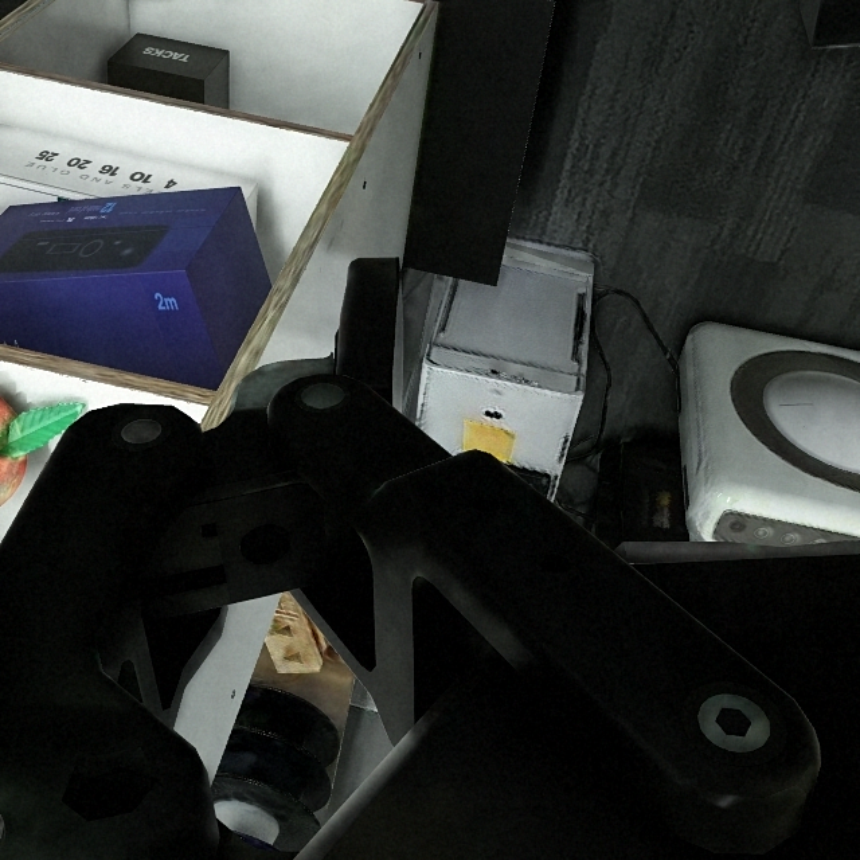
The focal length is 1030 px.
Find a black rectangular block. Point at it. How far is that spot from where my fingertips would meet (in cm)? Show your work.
Where the fingertips would meet: at (628, 289), depth ≈ 16.1 cm
Black rectangular block: at (504, 50), depth ≈ 98.1 cm
Ahead = object depth - fingertip depth = 98.1 - 16.1 = 82.0 cm
Right of the fingertips ≈ 4.0 cm
Down from the fingertips ≈ -34.0 cm
Straight-line distance = sqrt(ahead^2 + right^2 + down^2) = sqrt(82.0^2 + 4.0^2 + (-34.0)^2) = 88.9 cm
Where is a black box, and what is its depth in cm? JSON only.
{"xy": [212, 58], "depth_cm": 99.5}
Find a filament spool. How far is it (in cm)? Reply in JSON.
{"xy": [286, 759], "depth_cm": 129.6}
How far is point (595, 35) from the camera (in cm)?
143.2
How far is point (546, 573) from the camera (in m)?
0.079
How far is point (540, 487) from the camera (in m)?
1.467
